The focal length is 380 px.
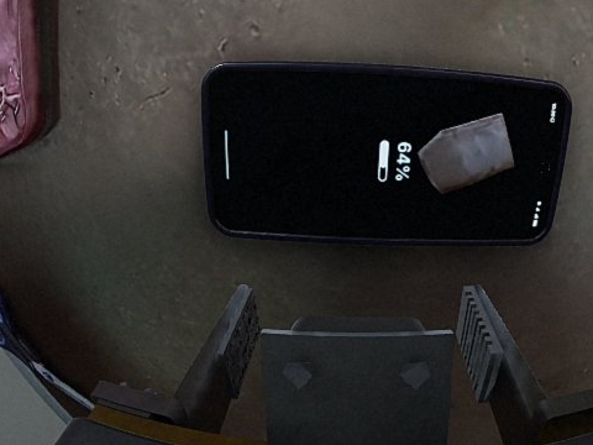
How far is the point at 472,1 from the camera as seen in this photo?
5.27 inches

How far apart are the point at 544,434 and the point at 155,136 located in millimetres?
198

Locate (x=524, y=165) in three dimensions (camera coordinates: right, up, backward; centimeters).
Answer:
(10.3, 2.4, -14.9)

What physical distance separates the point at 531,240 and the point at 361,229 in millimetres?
87

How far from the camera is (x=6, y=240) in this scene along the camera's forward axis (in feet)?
0.77

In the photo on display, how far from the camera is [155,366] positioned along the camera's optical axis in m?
0.25

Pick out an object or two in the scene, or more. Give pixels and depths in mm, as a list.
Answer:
- scissors [1,317]: 260 mm
- small flat scrap [487,157]: 144 mm

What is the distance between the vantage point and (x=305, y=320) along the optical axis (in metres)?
0.07

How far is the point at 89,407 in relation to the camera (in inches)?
11.41

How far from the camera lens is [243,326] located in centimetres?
13.4

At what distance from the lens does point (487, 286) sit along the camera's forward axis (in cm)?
18.9

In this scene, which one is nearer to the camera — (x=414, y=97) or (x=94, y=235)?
(x=414, y=97)

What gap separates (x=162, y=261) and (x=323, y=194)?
0.11m

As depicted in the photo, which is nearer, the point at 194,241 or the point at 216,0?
the point at 216,0

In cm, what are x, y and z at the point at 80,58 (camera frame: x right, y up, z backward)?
(-12.2, 8.3, -17.3)

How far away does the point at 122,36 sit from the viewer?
165mm

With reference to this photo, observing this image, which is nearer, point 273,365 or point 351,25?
point 273,365

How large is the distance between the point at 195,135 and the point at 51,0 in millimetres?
126
